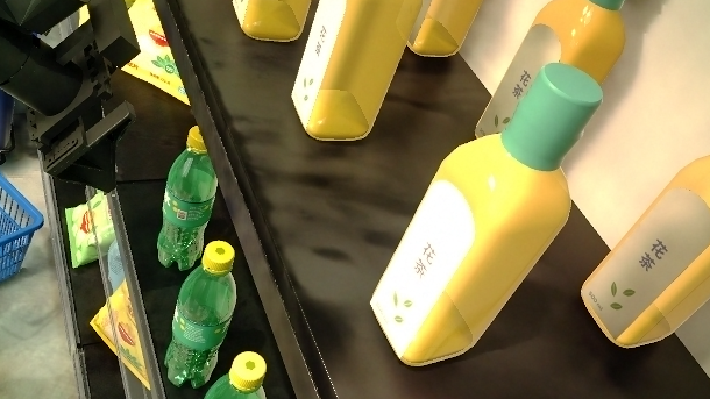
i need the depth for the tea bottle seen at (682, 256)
That's 426 millimeters.
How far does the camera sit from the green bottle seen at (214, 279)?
704 millimeters, roughly.
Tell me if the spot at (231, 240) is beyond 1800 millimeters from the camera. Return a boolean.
false
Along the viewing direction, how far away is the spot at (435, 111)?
Close to 631 millimeters.
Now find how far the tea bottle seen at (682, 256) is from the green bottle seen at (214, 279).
Around 447 millimeters.
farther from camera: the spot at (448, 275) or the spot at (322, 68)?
The spot at (322, 68), by depth.
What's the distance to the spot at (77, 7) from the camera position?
Depth: 577 millimeters.
